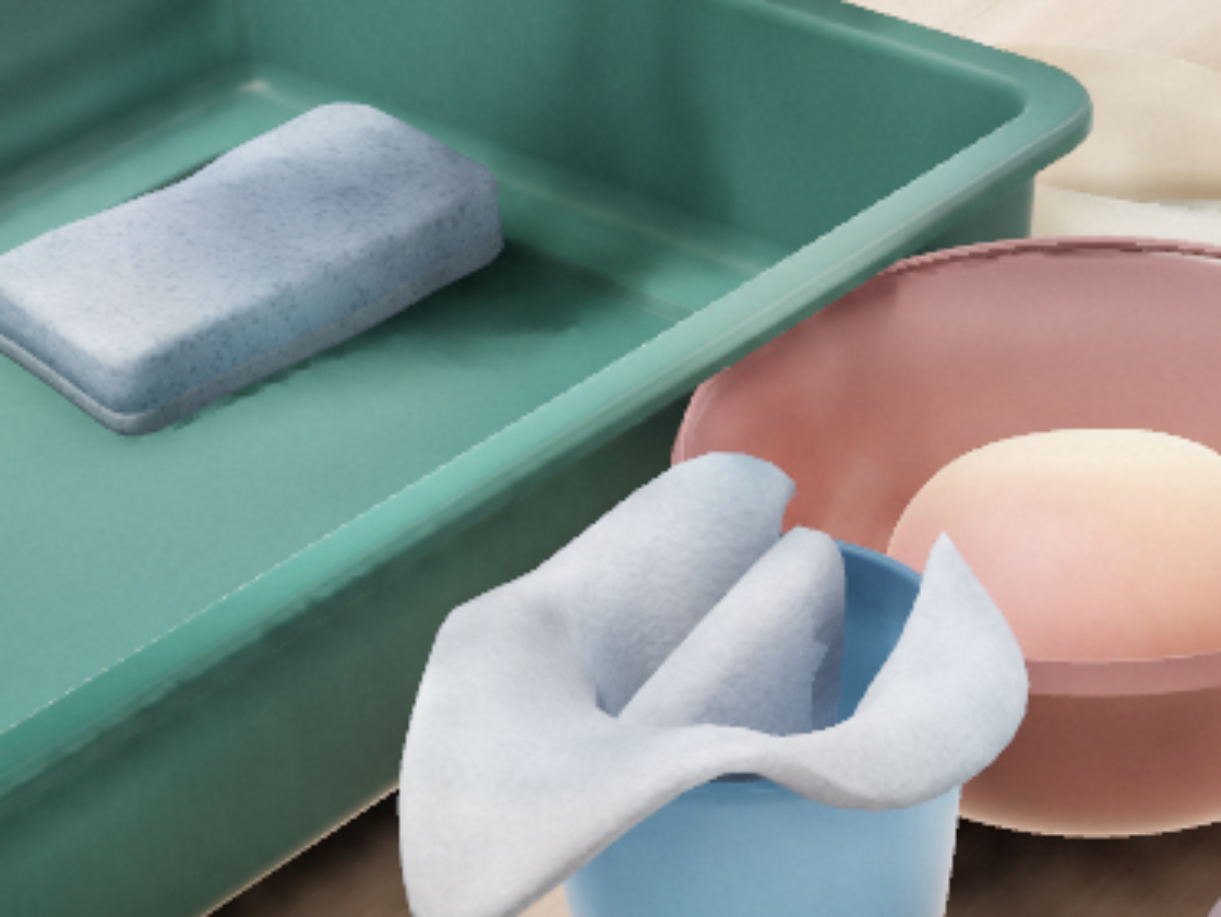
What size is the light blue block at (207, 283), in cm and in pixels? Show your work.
True size: about 11.3 cm
Opposite edges: (23, 368), (474, 160)
Size in pixels = sqrt((474 - 23)^2 + (368 - 160)^2) = 497 px
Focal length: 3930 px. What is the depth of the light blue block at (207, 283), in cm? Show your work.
Depth = focal length * true size / size in pixels = 3930 * 11.3 / 497 = 89.4 cm
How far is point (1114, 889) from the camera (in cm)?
68.6
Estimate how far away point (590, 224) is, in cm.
90.2
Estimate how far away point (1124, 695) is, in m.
0.637
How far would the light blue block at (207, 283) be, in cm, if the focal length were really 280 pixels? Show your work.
Depth = focal length * true size / size in pixels = 280 * 11.3 / 497 = 6.4 cm
